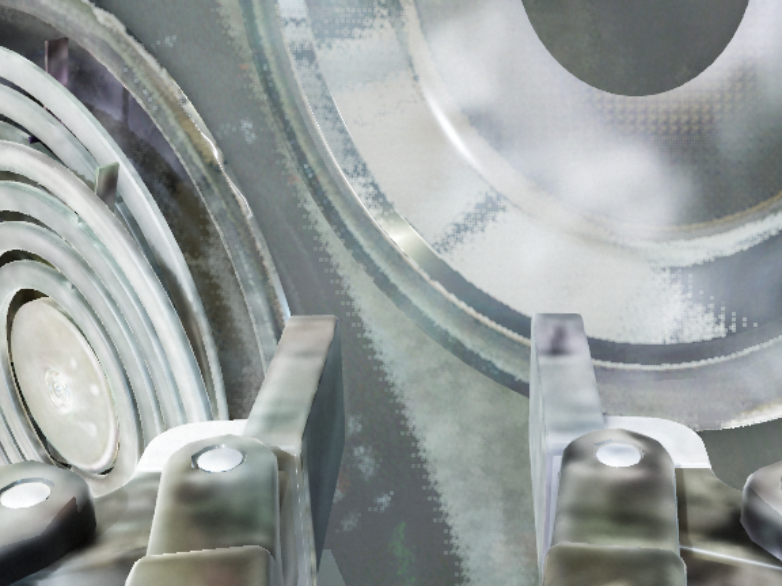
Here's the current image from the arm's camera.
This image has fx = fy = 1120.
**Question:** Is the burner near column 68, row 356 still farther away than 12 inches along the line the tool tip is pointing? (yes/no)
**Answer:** No

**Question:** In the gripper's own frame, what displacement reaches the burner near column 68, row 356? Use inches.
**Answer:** Left 4.4 inches, down 2.7 inches, forward 5.7 inches

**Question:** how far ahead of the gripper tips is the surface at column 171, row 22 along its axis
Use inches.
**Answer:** Approx. 5.7 inches

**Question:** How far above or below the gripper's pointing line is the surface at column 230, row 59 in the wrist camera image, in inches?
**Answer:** Up 0.8 inches

